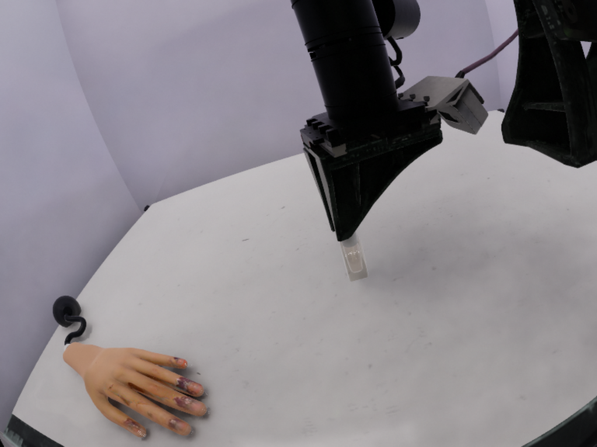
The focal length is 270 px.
direct distance point column 354, row 171–the clear nail polish bottle located at column 355, row 261 (m)	0.091
the clear nail polish bottle located at column 355, row 261 z distance from camera (m)	0.245
point column 169, row 417 range from camera (m)	0.169
measured depth of point column 347, row 162 (m)	0.178
point column 522, row 234 distance to camera (m)	0.240
measured depth of point column 141, row 445 (m)	0.160
3D dist point column 260, row 178 to point column 141, row 445 (m)	0.575
range to point column 260, row 178 (m)	0.640
